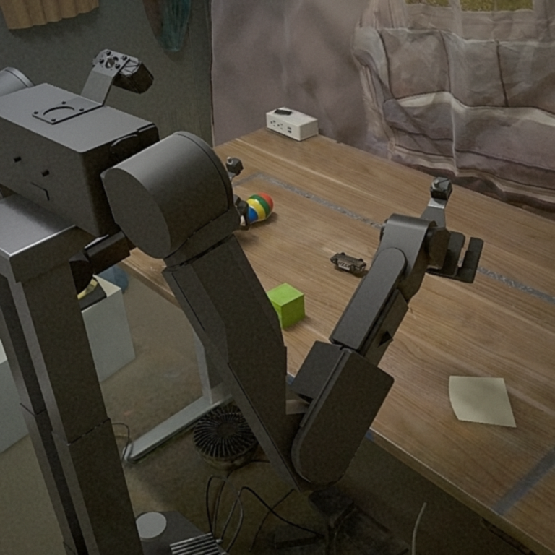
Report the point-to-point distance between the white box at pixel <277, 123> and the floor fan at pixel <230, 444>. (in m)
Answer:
0.92 m
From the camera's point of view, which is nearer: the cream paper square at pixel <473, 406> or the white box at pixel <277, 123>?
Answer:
The cream paper square
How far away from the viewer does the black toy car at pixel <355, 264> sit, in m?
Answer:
1.57 m
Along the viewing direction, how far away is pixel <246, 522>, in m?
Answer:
2.18 m
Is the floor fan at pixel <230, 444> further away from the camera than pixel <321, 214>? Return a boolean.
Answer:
True
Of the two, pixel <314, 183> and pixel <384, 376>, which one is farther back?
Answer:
Pixel <314, 183>
